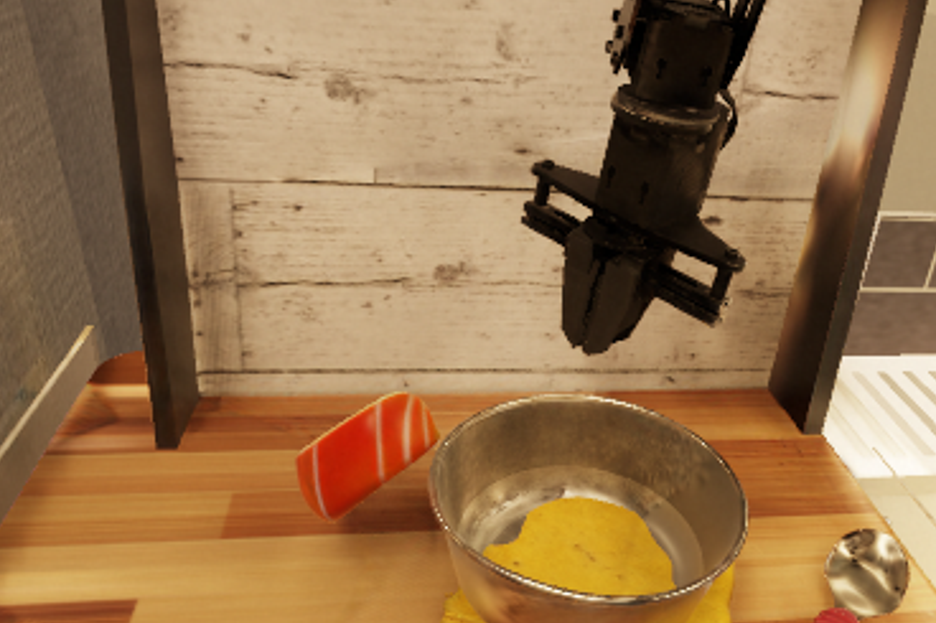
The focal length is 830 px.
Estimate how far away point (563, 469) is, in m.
0.372
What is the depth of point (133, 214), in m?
0.351
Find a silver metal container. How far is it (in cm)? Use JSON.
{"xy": [550, 448], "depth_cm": 36.9}
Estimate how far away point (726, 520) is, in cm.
31.8
